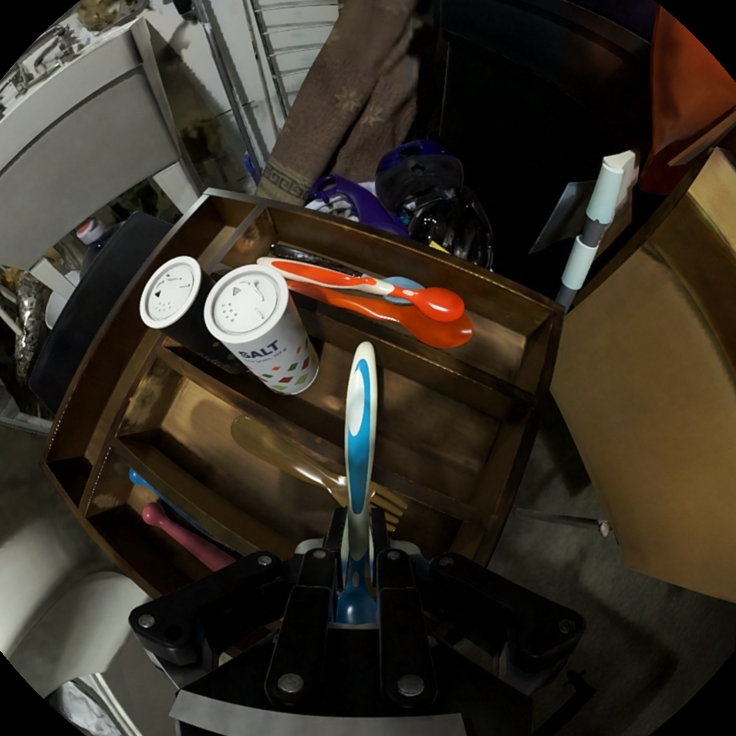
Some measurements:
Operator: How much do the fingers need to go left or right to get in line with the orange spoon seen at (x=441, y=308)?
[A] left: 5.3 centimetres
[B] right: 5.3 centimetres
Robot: [B] right: 5.3 centimetres
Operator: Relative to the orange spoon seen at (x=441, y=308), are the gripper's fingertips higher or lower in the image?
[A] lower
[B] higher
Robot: [A] lower
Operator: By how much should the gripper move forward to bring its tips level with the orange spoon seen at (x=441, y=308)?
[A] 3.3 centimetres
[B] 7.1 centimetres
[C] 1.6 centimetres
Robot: [B] 7.1 centimetres
